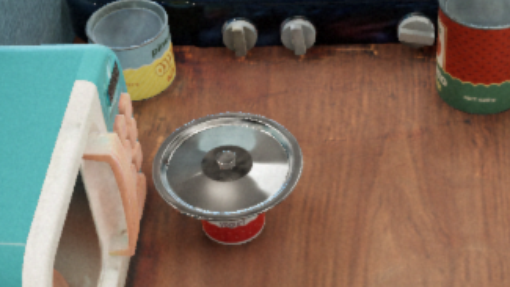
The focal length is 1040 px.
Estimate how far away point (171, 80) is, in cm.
84.8
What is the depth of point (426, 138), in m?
0.760
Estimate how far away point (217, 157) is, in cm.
67.8
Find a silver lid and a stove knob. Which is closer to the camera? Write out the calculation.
Silver lid: at (231, 181), depth ≈ 66.8 cm
Stove knob: at (411, 29), depth ≈ 82.0 cm
Compare the depths: 66.8 < 82.0
Closer: silver lid
